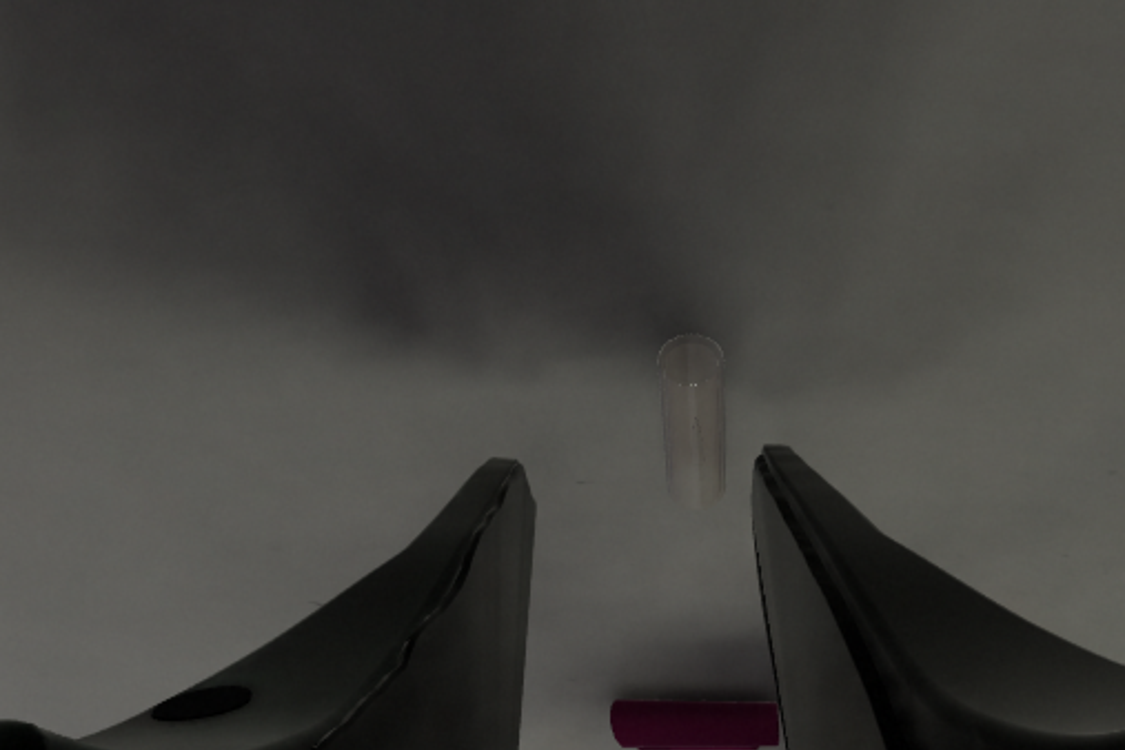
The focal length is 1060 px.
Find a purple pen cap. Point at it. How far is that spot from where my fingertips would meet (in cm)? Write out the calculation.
Where the fingertips would meet: pixel (642, 441), depth: about 14.2 cm
Purple pen cap: pixel (742, 726), depth: about 26.8 cm
Forward = object depth - fingertip depth = 26.8 - 14.2 = 12.6 cm
Right of the fingertips: about 2.6 cm
Down from the fingertips: about 7.4 cm
Total distance = sqrt(forward^2 + right^2 + down^2) = sqrt(12.6^2 + 2.6^2 + 7.4^2) = 14.8 cm
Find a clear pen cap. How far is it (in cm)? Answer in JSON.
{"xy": [700, 369], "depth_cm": 14.7}
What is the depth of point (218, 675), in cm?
8.1
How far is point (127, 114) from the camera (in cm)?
12.6
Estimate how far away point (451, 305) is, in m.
0.151
